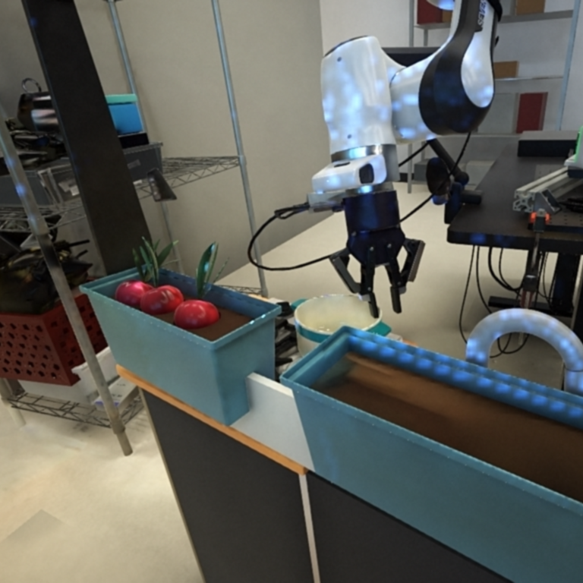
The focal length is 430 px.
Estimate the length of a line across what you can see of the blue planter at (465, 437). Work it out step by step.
Real size ≈ 14.3 cm
Opposite edges: (435, 538), (486, 368)
Size in pixels = √((486 - 435)² + (538 - 368)²) = 177 px
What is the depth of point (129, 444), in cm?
125.6
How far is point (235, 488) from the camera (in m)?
0.62
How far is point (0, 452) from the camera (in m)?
1.30
